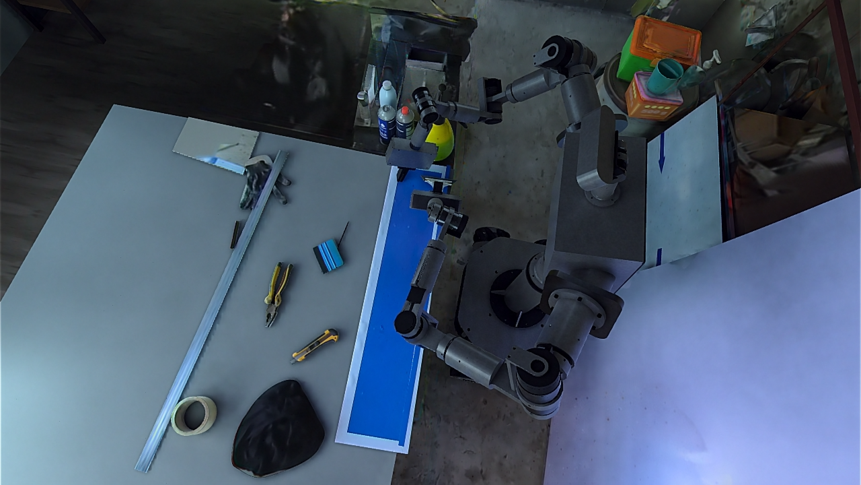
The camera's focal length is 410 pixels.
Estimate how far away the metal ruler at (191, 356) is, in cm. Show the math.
Real size: about 99.4 cm
Edge pixels: (140, 470), (285, 151)
Size in the image = sqrt((285 - 140)^2 + (470 - 151)^2) = 350 px
Distance from the camera = focal length * real size / size in the image = 410 * 99.4 / 350 = 116.4 cm
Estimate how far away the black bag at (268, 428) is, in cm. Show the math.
Real size: about 19.8 cm
Edge pixels: (254, 402), (290, 468)
Size in the image = sqrt((290 - 254)^2 + (468 - 402)^2) = 75 px
Distance from the camera = focal length * real size / size in the image = 410 * 19.8 / 75 = 108.2 cm
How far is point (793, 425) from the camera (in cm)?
97.4
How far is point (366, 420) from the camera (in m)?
1.145
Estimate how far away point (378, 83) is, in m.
1.744
